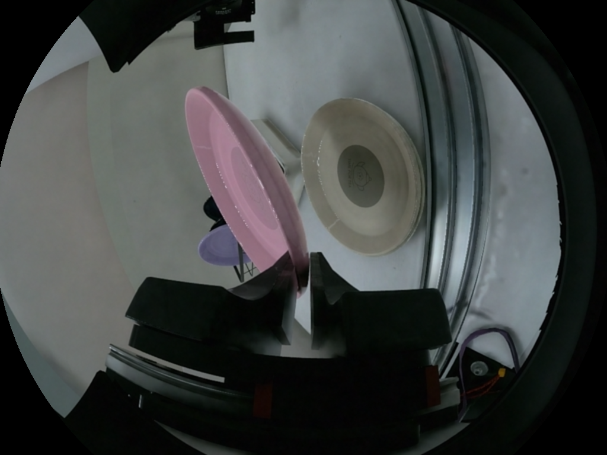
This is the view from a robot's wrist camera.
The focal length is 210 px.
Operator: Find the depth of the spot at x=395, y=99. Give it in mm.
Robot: about 193 mm
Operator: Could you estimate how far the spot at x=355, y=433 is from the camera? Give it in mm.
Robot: about 22 mm
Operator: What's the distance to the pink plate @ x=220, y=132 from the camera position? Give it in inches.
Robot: about 7 in
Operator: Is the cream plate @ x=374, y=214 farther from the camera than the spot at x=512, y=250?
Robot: yep
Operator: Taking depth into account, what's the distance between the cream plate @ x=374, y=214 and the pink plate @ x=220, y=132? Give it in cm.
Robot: about 20 cm
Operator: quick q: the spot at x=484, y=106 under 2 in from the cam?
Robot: nope
